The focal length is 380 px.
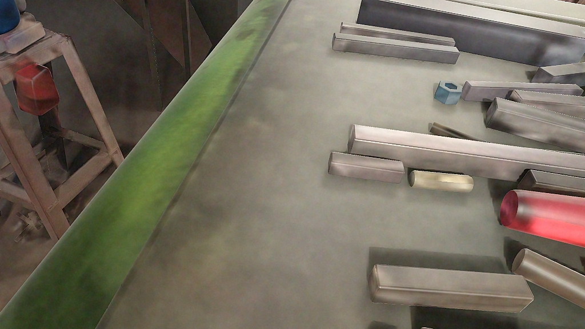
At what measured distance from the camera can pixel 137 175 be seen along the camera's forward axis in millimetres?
139

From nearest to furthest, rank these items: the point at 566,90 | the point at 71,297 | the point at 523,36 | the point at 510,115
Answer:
the point at 71,297 → the point at 510,115 → the point at 566,90 → the point at 523,36

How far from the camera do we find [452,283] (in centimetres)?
9.4

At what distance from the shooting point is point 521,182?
134 millimetres

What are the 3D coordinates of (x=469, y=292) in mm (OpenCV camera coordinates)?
(44, 31, 93)

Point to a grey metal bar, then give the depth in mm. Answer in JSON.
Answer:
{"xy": [508, 113], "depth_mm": 156}

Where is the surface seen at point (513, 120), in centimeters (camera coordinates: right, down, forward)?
(9.2, -1.8, 15.7)

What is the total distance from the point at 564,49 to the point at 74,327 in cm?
25.3

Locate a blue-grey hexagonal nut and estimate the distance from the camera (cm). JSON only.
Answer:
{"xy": [443, 95], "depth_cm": 17.2}

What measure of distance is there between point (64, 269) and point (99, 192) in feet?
0.138

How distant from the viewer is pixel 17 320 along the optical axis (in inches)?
3.91

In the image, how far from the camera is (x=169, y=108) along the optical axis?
18.3 centimetres

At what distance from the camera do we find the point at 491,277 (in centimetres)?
9.7

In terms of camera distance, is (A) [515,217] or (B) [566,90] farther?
(B) [566,90]

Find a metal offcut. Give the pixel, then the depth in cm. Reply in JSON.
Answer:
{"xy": [400, 292], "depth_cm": 9.2}

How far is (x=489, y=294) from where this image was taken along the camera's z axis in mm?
93

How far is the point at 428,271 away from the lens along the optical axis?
0.096 metres

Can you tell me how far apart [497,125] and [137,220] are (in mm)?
146

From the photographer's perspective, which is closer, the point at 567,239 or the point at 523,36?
the point at 567,239

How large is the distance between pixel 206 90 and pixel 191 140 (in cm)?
4.1
